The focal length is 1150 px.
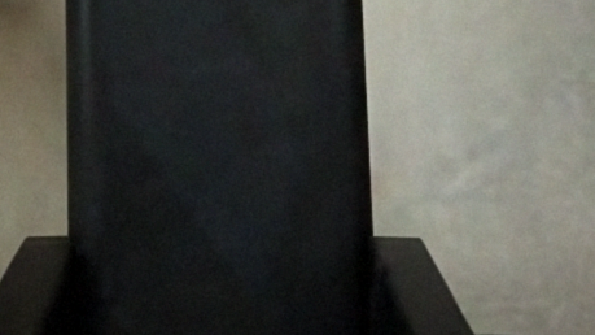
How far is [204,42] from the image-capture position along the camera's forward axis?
14.0cm

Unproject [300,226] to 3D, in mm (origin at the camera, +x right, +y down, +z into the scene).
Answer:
(0, 7, 140)

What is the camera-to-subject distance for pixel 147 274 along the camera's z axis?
13.6 cm

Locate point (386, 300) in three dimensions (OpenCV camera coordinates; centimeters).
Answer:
(1.0, 1.5, 12.7)

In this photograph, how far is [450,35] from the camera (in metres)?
0.28

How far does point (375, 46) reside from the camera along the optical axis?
0.953ft

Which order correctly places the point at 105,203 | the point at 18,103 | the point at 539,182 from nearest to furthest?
the point at 105,203
the point at 539,182
the point at 18,103

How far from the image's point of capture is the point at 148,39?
13.9 cm

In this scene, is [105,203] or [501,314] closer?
[105,203]

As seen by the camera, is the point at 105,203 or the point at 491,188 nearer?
the point at 105,203

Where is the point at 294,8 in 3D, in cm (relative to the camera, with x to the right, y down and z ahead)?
(0.0, -2.0, 14.3)

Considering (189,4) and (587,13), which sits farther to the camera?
(587,13)

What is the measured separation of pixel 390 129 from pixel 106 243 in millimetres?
161

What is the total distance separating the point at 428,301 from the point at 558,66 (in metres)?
0.17

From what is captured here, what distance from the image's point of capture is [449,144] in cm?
28.5

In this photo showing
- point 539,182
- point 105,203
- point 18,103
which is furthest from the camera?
point 18,103

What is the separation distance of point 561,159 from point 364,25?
58mm

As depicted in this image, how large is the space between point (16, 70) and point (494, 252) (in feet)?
0.53

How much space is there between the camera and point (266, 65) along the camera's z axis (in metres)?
0.14

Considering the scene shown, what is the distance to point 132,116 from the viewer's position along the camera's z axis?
0.14 m

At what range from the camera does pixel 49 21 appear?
1.147 feet

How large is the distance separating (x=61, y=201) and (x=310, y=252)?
0.22m

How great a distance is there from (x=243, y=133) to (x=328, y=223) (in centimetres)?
1.5
